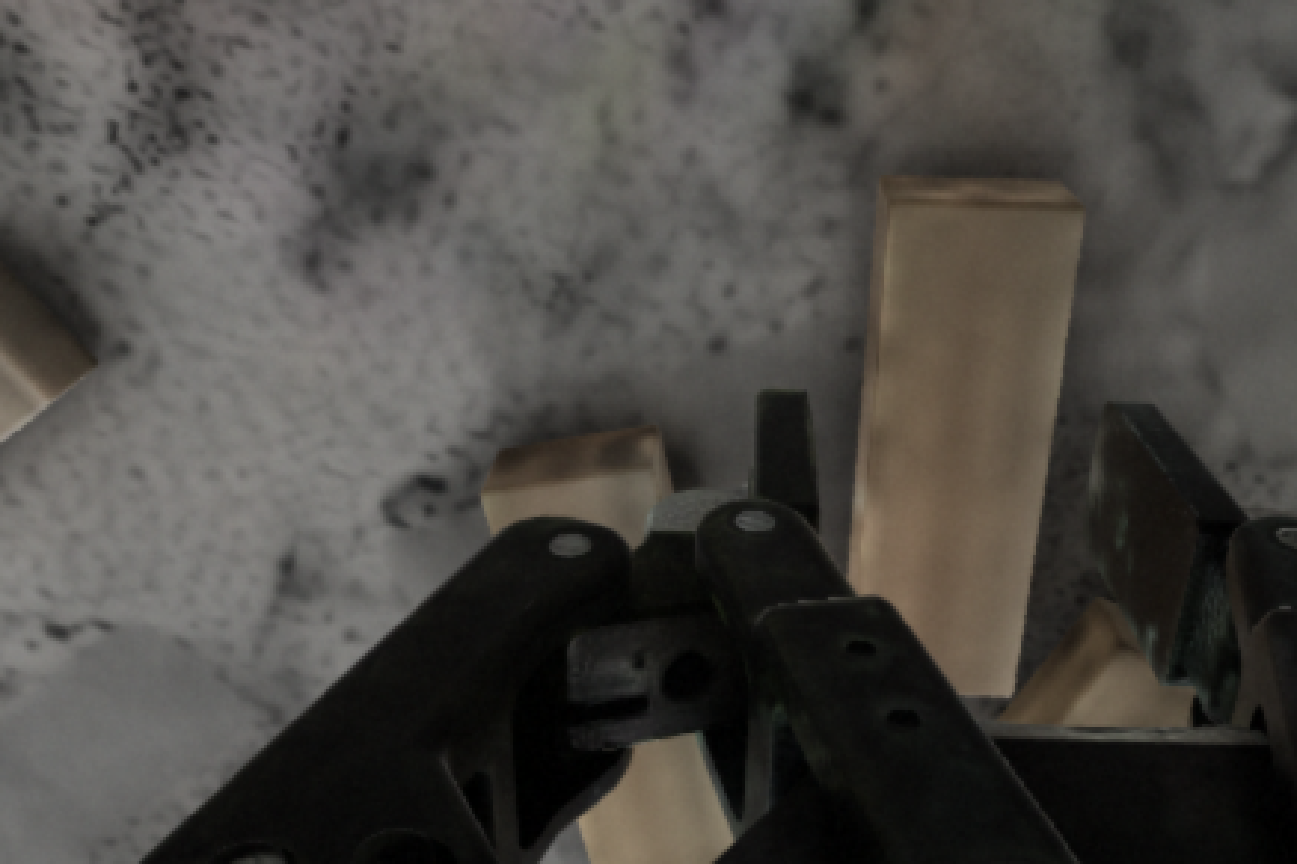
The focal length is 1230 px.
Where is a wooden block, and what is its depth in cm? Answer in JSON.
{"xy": [924, 426], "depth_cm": 16.7}
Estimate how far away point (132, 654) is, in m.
0.20
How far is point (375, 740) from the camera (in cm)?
9.1
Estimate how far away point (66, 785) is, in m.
0.21
